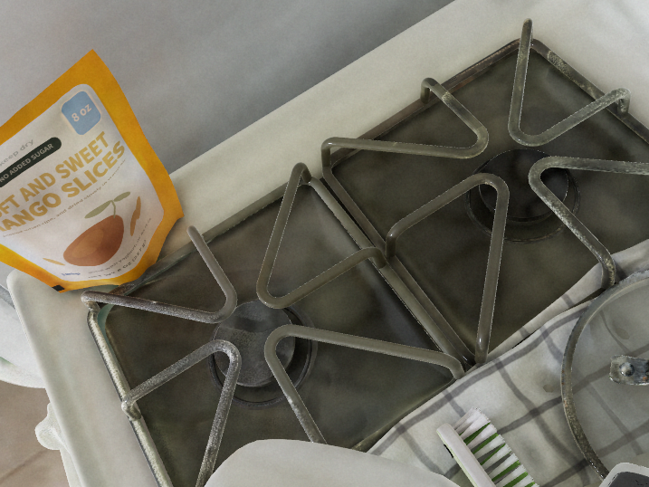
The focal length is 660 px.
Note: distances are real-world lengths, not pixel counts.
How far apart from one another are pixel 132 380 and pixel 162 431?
0.158 ft

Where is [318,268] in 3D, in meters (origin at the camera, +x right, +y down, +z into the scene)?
(-0.005, 0.020, 0.529)

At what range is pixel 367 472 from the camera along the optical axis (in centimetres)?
26.0

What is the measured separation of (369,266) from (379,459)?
24.6 cm

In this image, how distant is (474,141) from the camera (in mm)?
558

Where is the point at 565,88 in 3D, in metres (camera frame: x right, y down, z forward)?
(0.196, -0.126, 0.555)

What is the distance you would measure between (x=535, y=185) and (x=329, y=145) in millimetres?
156

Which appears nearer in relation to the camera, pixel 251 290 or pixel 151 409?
pixel 151 409

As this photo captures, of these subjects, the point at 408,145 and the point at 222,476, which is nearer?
the point at 222,476

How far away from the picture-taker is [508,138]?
1.817 ft

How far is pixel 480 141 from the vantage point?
0.495 m

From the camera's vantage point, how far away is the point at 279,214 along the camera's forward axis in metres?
0.497

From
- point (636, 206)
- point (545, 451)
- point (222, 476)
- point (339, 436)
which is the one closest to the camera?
point (222, 476)

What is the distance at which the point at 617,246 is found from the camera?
492 millimetres

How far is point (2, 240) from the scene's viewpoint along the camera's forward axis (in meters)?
0.439

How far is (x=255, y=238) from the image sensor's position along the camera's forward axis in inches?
21.54

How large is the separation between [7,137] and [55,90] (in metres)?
0.039

